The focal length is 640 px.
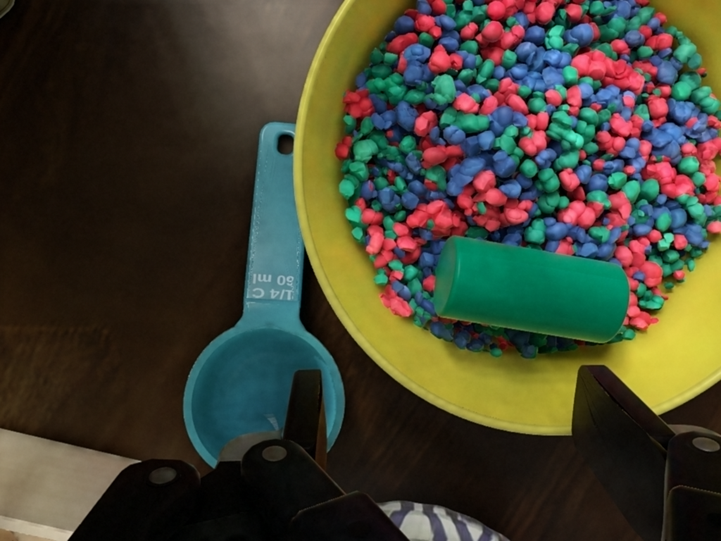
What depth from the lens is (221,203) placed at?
10.62 inches

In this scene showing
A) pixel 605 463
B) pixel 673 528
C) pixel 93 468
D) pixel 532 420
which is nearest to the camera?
pixel 673 528

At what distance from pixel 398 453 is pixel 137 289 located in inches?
5.37

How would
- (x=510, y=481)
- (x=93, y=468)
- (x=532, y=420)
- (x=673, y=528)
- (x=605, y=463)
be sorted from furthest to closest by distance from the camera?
(x=510, y=481), (x=93, y=468), (x=532, y=420), (x=605, y=463), (x=673, y=528)

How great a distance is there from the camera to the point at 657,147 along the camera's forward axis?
231 mm

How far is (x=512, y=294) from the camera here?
0.21m

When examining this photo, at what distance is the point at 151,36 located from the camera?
0.26 m

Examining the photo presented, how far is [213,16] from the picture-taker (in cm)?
26.0

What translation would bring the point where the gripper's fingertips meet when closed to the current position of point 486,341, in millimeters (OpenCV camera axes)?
(26, -6, 73)

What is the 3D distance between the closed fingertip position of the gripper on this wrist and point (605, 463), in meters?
0.04

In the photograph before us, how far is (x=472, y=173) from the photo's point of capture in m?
0.22

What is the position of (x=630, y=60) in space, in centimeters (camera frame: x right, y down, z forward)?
(9.9, -7.7, 23.5)

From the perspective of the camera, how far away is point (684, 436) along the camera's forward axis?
118 millimetres

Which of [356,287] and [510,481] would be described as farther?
[510,481]

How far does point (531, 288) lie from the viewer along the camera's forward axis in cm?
20.7

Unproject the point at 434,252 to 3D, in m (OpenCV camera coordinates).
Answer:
(0.027, -0.007, 0.235)

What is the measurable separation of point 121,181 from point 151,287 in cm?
4.6

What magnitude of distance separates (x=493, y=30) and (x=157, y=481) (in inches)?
6.92

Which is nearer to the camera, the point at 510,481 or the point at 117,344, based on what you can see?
the point at 117,344

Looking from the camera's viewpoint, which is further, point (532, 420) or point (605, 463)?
point (532, 420)

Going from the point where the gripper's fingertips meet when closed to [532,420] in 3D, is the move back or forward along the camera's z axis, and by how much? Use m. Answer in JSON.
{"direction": "forward", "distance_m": 0.049}

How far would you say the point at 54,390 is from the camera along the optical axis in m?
0.28

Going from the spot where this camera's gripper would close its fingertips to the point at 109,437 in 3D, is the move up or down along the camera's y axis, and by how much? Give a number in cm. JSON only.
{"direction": "down", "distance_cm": 4.1}

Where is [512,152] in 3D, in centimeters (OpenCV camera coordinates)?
(5.1, -4.0, 21.5)

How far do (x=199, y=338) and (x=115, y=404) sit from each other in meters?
0.05

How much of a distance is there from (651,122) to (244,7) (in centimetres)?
16.4
